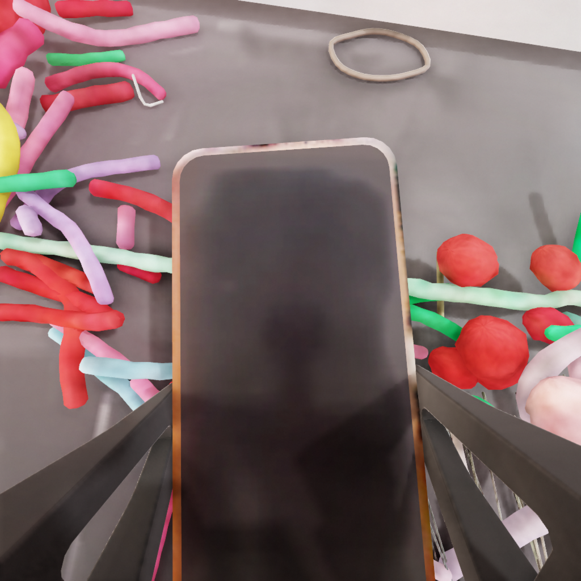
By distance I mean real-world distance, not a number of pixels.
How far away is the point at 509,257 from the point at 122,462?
177 millimetres

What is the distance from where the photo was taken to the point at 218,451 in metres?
0.10

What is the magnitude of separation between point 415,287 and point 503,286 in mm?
64

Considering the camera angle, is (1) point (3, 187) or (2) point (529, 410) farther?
(1) point (3, 187)

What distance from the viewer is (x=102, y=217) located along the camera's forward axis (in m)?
0.15

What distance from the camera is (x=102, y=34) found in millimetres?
156

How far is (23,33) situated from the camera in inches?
5.42

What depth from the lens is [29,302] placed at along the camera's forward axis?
0.458 feet

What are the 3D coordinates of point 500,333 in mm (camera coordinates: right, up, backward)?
(72, -15, -111)

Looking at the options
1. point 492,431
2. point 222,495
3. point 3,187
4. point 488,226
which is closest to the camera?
point 492,431

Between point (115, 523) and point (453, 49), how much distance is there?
0.28m

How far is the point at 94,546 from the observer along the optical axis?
12.6 cm

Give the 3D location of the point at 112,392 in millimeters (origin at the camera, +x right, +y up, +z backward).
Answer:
(-75, -43, -136)

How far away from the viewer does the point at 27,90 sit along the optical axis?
141 millimetres

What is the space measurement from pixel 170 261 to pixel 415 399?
105mm

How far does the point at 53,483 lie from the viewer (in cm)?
6.2

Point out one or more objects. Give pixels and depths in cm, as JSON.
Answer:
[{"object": "lilac pipe cleaner scrap", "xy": [72, 234], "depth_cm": 13.2}, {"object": "rubber band", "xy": [422, 51], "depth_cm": 17.2}, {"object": "phone", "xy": [265, 310], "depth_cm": 10.8}, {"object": "long light green pipe cleaner", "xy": [492, 295], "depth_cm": 12.7}, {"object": "green pipe cleaner scrap", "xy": [69, 181], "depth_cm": 13.1}]

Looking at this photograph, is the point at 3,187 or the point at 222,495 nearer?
the point at 222,495
